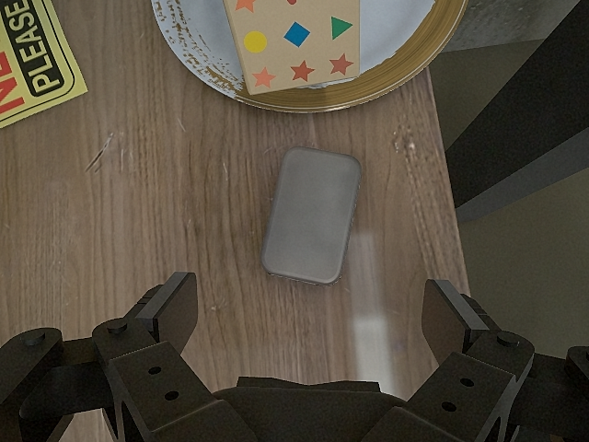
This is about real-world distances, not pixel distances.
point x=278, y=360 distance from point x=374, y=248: 107 mm
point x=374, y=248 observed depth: 291 mm
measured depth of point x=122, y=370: 78 mm
